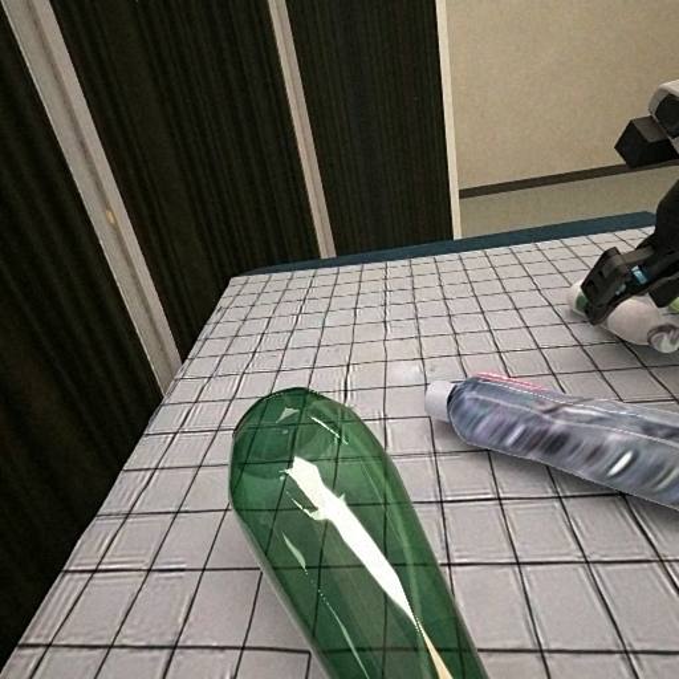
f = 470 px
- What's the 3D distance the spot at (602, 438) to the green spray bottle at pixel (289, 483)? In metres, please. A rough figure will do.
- Roughly 0.20 meters
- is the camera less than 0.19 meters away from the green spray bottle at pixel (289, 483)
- No
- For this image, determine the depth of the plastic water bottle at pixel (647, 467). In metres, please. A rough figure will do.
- Roughly 0.28 meters
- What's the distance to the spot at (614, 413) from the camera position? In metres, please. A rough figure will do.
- Roughly 0.30 meters
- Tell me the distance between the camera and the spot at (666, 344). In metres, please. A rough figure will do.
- Roughly 0.42 meters
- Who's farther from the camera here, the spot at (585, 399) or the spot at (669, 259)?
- The spot at (669, 259)
